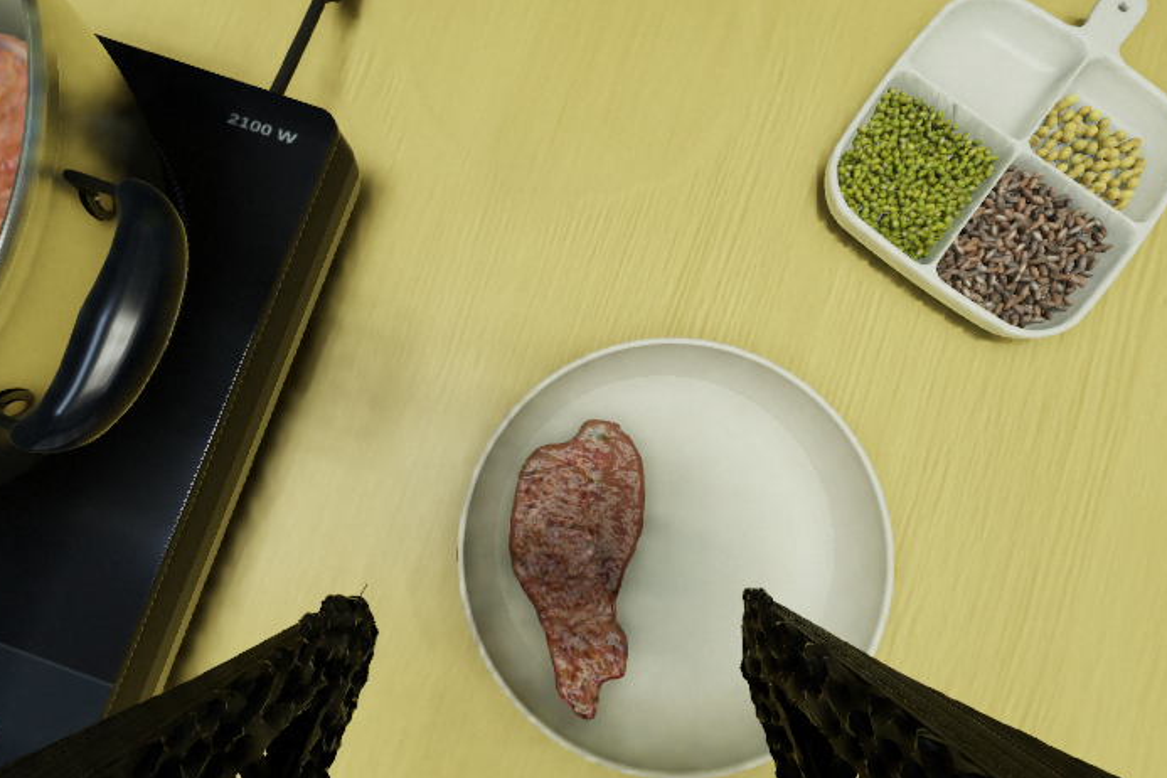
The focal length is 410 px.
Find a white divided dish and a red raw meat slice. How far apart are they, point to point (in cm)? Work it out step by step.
White divided dish: pixel (1061, 179), depth ≈ 22.4 cm
Red raw meat slice: pixel (573, 602), depth ≈ 21.2 cm
Difference across the image ≈ 35.0 cm
Depth difference = 22.4 - 21.2 = 1.2 cm
Total distance = √(difference across the image² + depth difference²) = √(35.0² + 1.2²) = 35.0 cm
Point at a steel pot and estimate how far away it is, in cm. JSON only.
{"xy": [95, 300], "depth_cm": 10.7}
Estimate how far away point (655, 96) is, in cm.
24.8
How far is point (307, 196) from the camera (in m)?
0.190
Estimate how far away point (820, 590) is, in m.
0.221
